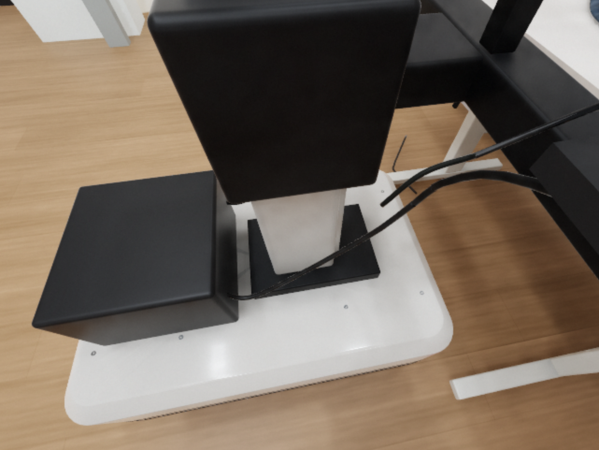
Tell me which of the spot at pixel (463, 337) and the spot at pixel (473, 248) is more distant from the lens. the spot at pixel (473, 248)
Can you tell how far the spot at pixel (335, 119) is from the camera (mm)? 240 millimetres
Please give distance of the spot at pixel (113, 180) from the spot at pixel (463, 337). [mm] 1580 millimetres
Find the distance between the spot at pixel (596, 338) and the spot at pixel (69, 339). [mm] 1741 millimetres
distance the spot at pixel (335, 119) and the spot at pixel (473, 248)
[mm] 1047 millimetres
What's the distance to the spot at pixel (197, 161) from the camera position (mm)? 1384 millimetres
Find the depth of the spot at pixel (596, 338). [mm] 824 millimetres
